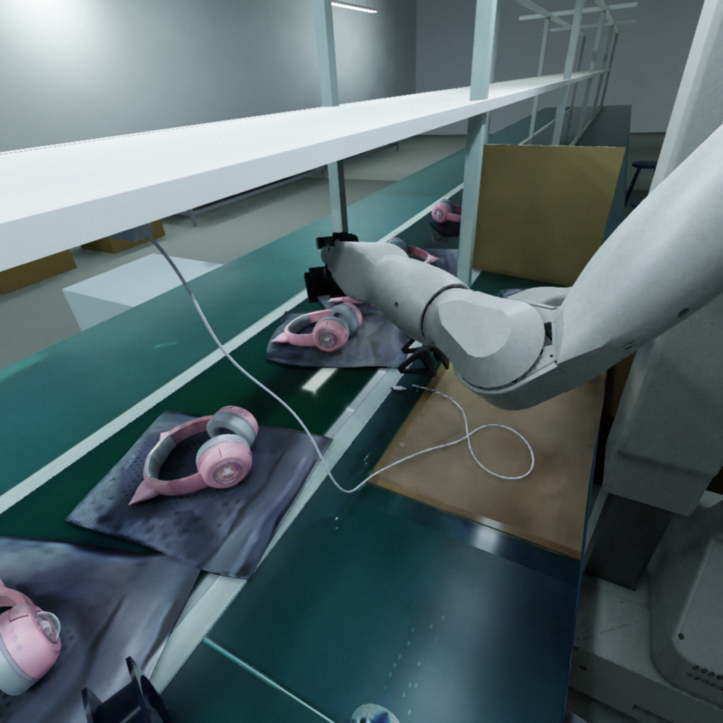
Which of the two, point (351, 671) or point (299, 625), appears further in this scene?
point (299, 625)

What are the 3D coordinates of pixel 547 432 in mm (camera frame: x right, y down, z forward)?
(355, 135, 814)

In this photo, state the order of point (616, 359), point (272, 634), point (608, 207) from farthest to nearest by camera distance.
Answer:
point (608, 207) > point (272, 634) > point (616, 359)

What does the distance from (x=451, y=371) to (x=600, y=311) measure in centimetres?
60.4

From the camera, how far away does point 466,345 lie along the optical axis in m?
0.47

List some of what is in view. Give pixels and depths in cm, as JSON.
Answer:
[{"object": "pink headphones", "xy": [234, 451], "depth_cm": 70.7}]

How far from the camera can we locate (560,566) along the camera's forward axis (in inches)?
23.49

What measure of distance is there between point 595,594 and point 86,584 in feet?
3.50

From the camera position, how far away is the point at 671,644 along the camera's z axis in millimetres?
838

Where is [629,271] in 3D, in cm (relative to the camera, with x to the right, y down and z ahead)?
(24.3, -8.2, 38.8)

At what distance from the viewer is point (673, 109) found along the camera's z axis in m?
0.66

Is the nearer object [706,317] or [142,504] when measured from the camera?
[706,317]

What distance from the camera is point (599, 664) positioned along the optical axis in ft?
3.06

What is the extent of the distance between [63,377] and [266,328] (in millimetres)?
524

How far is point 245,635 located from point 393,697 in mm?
198

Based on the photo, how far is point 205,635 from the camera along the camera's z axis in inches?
21.57

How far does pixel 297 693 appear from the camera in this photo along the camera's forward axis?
0.49 metres

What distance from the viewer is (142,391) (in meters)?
1.01
